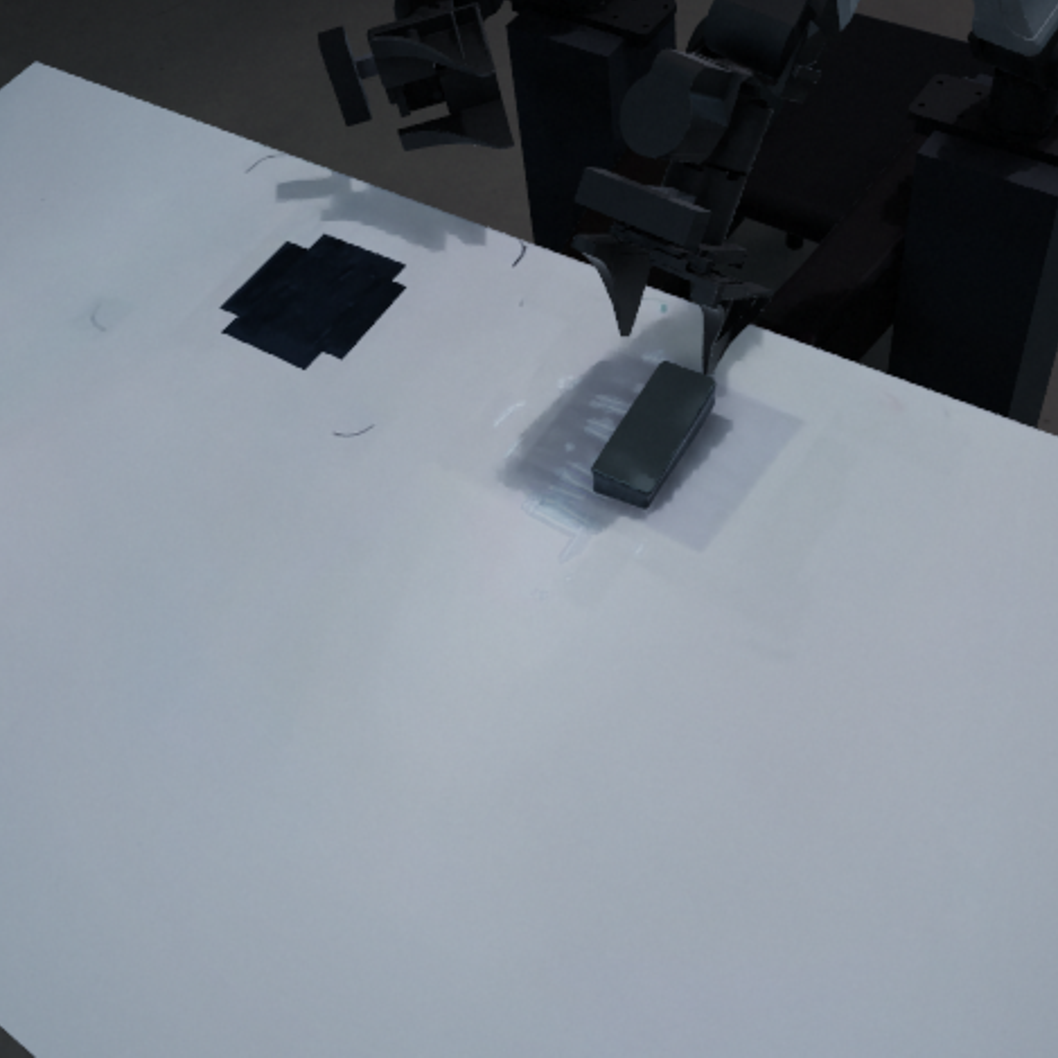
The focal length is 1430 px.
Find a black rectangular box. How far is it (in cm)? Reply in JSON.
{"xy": [639, 436], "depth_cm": 112.6}
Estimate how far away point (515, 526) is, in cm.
112.6
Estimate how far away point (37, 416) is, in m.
1.298
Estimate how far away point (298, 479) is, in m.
1.196
